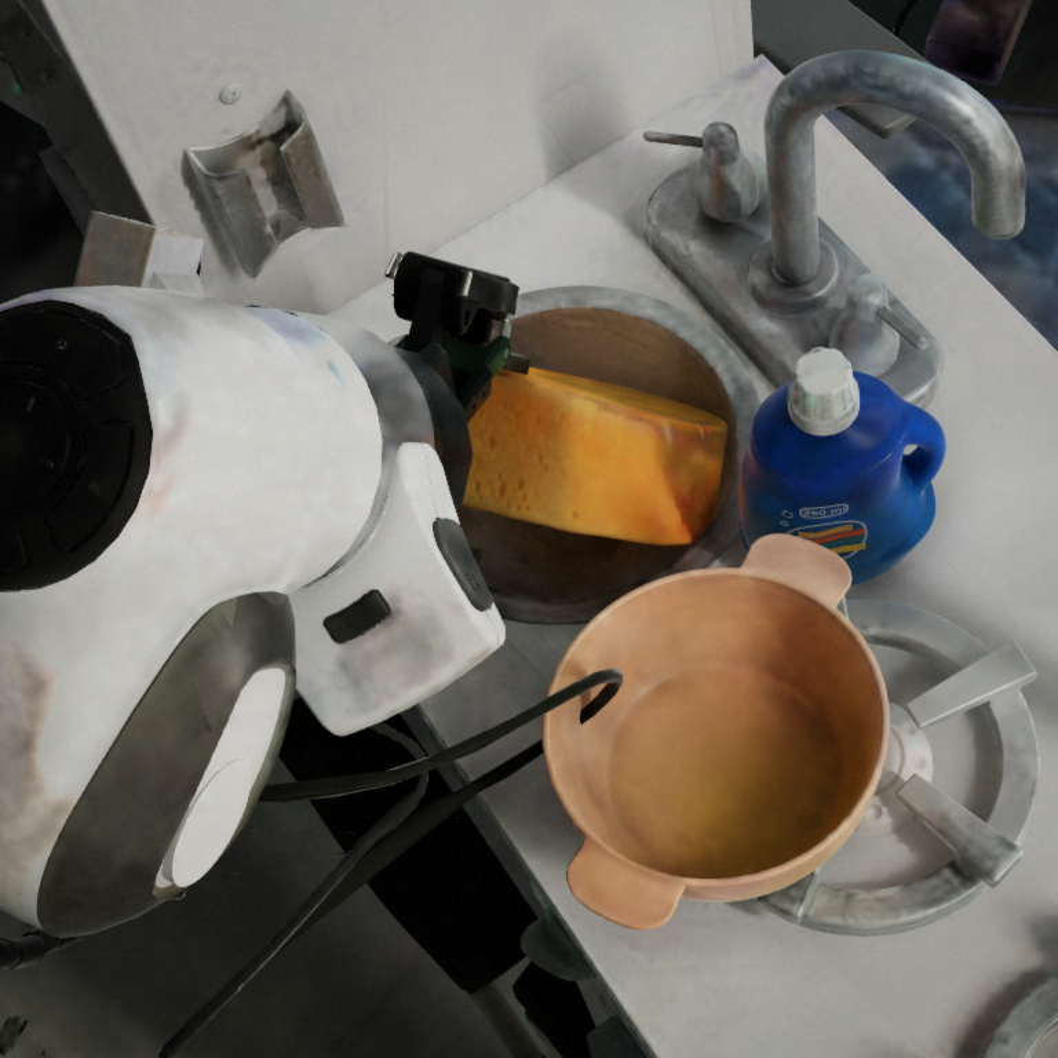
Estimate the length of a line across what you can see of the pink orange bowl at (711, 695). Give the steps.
Actual span ≈ 12.0 cm
Opposite edges: (549, 780), (882, 679)
Span in pixels = √((882 - 549)² + (780 - 679)²) = 348 px
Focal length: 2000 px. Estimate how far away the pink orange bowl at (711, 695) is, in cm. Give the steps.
Depth = focal length × actual span / span in pixels = 2000 × 12.0 / 348 = 69.0 cm
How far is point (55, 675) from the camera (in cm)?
49.4
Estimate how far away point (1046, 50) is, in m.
1.988
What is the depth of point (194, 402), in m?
0.485
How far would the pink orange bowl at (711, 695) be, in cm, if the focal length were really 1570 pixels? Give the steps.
Depth = focal length × actual span / span in pixels = 1570 × 12.0 / 348 = 54.1 cm
